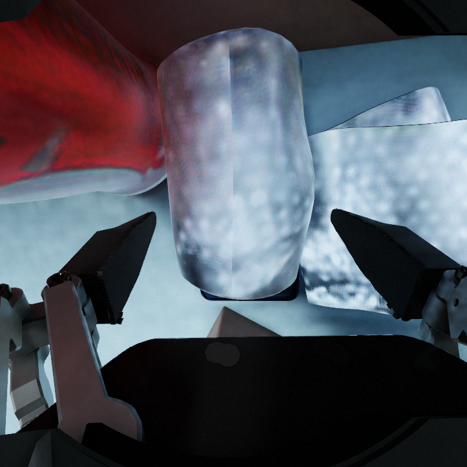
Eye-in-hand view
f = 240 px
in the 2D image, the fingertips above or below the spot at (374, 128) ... Below
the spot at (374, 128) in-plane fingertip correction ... Right: 6.9 cm, up: 4.2 cm
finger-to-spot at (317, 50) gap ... 12.0 cm
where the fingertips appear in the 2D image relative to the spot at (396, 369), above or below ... Above
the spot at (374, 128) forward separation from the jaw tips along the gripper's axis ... 0.9 cm
